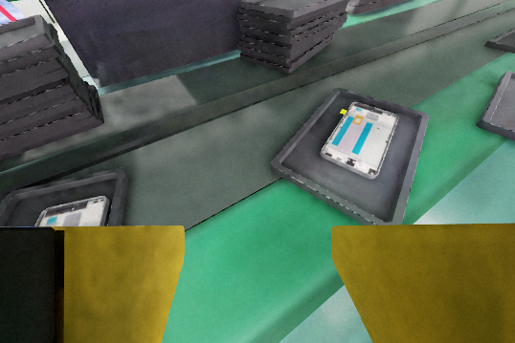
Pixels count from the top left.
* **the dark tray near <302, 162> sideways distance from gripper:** Right: 0.085 m.
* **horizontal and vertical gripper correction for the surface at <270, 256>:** Right: 0.026 m, down: 0.077 m.
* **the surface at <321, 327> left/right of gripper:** Right.
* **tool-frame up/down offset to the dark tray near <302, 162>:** Up: 0.017 m.
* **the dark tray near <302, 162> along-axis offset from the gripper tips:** 0.198 m.
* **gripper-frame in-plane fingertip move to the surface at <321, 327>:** Right: 0.063 m, down: 0.116 m.
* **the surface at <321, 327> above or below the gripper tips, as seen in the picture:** Below.
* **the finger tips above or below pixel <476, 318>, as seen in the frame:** Above.
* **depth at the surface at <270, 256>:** 0.202 m.
